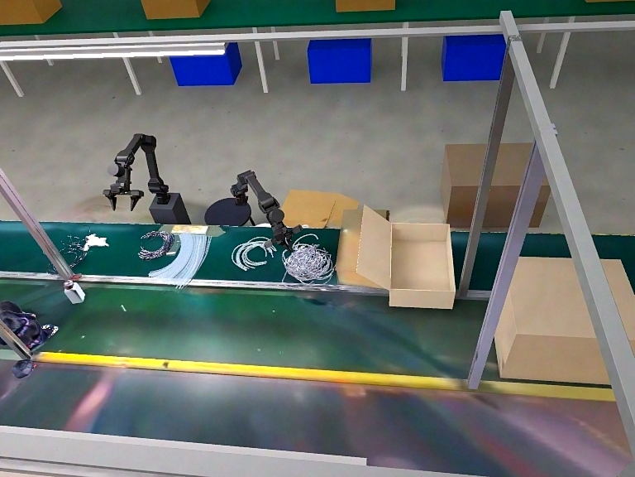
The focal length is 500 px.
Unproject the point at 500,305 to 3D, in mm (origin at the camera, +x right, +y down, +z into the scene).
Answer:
(560, 206, 1514)

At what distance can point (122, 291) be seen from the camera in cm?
241.1

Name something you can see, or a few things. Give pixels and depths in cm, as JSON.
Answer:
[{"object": "flat rectangular block", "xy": [210, 233], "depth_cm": 261.8}, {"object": "open carton", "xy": [418, 273], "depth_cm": 229.7}]

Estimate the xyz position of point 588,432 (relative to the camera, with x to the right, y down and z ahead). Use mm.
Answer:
(967, 693, 1769)

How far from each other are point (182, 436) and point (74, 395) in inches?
20.76

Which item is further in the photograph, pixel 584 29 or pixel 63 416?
pixel 63 416

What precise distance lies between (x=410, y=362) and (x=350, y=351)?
25.1 centimetres

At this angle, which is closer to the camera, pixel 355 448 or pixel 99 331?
pixel 355 448

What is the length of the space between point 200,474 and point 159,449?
3.41 inches

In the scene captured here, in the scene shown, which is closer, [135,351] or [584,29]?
[584,29]

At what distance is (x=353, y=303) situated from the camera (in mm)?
2243

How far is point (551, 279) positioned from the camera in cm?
185.8

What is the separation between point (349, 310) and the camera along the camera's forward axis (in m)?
2.22

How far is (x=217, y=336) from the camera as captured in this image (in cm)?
218.3

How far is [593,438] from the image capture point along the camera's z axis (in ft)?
5.75

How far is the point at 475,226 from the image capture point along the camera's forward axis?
187.7cm

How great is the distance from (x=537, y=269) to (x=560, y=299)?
5.85 inches

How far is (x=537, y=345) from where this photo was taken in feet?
5.74
